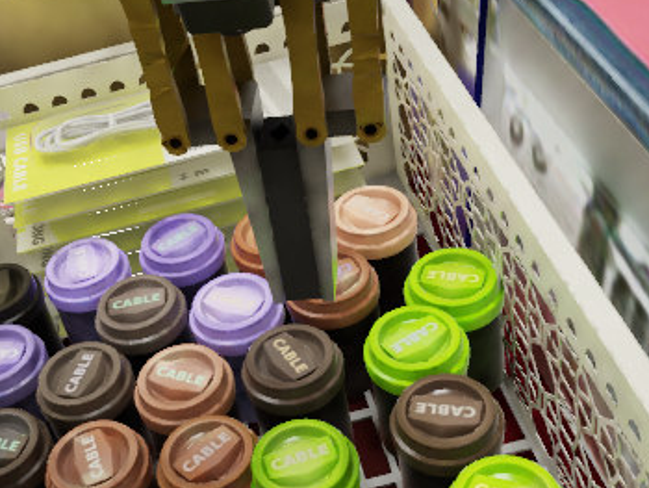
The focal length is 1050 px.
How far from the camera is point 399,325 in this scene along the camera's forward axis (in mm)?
532

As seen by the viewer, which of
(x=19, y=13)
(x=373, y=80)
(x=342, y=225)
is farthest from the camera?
(x=19, y=13)

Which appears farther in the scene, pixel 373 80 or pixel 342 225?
pixel 342 225

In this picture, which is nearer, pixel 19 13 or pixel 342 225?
pixel 342 225

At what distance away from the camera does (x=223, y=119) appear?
12.83 inches

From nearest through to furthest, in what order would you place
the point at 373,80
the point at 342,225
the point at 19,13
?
the point at 373,80 < the point at 342,225 < the point at 19,13

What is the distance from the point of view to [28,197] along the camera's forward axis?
1.931 ft

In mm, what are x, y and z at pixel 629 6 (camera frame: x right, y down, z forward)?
(121, -95, 431)

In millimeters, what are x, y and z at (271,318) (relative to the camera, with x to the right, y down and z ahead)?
(-28, 39, 550)

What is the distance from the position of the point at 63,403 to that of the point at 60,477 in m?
0.046

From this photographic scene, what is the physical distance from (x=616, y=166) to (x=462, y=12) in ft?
0.618

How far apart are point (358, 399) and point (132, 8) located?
0.338 metres

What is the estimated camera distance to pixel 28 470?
19.40 inches

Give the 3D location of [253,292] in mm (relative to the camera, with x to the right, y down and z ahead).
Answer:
(-39, 26, 566)

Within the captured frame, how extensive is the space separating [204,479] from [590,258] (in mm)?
214

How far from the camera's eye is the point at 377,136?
1.071 feet

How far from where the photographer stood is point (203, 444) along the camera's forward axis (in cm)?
48.4

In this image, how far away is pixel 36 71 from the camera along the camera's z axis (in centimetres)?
64.2

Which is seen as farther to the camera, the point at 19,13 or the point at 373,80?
the point at 19,13

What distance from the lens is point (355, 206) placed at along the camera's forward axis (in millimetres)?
602

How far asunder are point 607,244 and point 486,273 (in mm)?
68

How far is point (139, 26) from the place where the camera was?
0.306 m

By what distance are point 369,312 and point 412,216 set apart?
7.2cm
